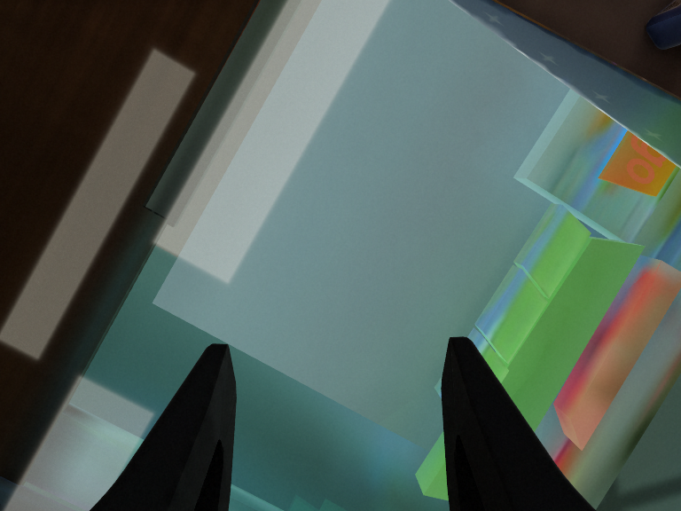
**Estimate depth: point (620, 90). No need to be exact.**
about 20 centimeters

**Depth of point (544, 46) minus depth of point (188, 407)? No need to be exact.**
about 11 centimeters

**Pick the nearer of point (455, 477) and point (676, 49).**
point (455, 477)

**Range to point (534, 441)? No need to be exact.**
about 8 centimeters

